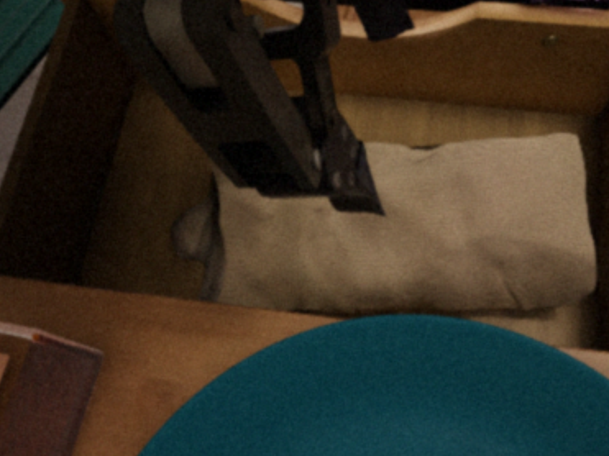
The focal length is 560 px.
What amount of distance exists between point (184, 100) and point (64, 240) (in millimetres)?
265

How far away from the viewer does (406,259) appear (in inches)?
12.37

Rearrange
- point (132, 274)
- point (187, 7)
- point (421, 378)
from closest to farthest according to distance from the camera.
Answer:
point (187, 7)
point (421, 378)
point (132, 274)

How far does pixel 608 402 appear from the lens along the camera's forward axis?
0.207 m

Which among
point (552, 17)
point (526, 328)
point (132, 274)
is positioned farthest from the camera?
point (132, 274)

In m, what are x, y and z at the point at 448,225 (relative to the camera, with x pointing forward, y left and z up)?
(0.307, -0.080, 0.001)

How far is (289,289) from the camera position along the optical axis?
1.126ft

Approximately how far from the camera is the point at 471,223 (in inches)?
11.98

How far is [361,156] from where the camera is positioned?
7.39 inches

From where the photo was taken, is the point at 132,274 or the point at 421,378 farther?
the point at 132,274

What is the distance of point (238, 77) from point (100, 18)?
303mm

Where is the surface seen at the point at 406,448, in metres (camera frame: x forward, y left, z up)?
(0.225, -0.042, -0.091)

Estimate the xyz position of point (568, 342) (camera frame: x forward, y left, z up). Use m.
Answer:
(0.330, -0.160, -0.069)

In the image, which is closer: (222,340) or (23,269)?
(222,340)

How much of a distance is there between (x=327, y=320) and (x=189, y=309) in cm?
6.4

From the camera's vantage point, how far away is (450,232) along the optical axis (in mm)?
306

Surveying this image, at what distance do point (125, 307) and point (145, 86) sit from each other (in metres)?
0.222

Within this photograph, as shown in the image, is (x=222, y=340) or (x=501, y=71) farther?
(x=501, y=71)

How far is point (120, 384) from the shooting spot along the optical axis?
0.824ft

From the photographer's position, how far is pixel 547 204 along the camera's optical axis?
0.302m

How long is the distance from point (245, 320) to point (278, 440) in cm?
5.5

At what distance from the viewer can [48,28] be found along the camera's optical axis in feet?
1.698

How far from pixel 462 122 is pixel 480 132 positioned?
0.047 feet
